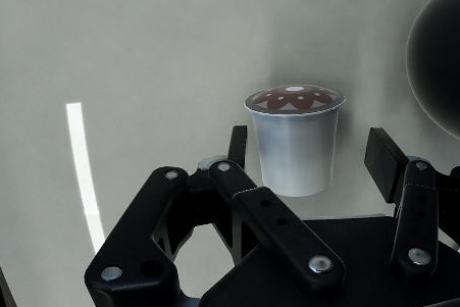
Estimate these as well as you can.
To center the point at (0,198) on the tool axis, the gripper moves 222 millimetres to the left and 58 millimetres down.
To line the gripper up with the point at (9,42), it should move 195 millimetres to the left and 53 millimetres up.
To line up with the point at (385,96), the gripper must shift right.
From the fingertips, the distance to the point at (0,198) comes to 230 millimetres.
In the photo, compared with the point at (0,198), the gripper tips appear higher.
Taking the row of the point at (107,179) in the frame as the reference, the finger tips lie above it.
